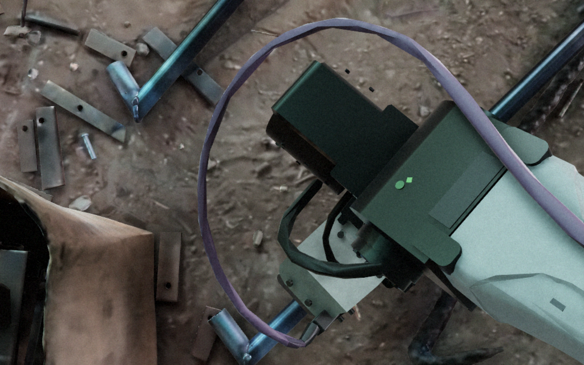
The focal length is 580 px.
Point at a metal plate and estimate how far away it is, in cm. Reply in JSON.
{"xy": [169, 272], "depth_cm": 53.9}
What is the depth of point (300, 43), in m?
0.547
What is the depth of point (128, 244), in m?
0.503
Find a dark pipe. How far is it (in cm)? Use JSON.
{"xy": [201, 31], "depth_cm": 53.0}
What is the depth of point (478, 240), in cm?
22.0
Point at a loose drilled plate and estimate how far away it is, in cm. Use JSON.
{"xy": [101, 40], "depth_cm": 55.7}
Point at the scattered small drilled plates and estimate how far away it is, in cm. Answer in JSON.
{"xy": [49, 159], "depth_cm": 55.2}
